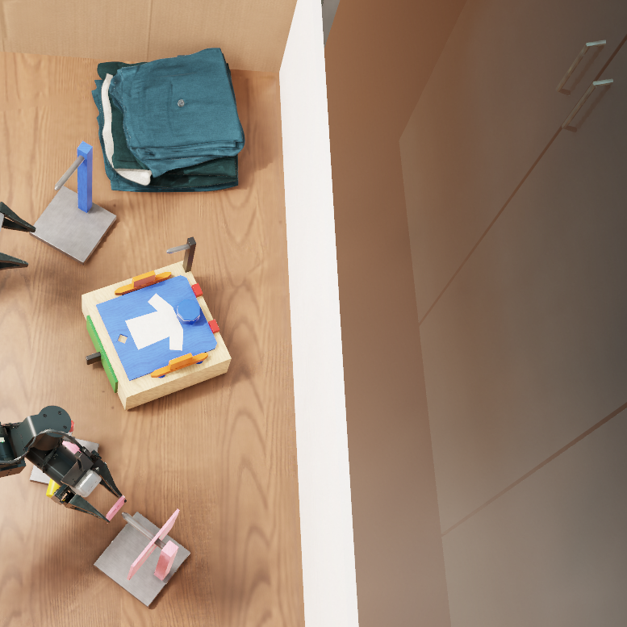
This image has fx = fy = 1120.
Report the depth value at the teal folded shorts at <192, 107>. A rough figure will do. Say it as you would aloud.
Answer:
two hundred thirty-nine centimetres
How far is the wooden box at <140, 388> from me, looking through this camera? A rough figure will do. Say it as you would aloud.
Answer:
two hundred fifteen centimetres
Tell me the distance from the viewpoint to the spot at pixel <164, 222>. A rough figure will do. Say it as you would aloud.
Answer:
two hundred thirty-nine centimetres
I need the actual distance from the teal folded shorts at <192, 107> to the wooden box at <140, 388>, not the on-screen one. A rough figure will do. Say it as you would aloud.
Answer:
sixty-three centimetres
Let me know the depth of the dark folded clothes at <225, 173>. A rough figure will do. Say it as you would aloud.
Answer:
two hundred forty-one centimetres
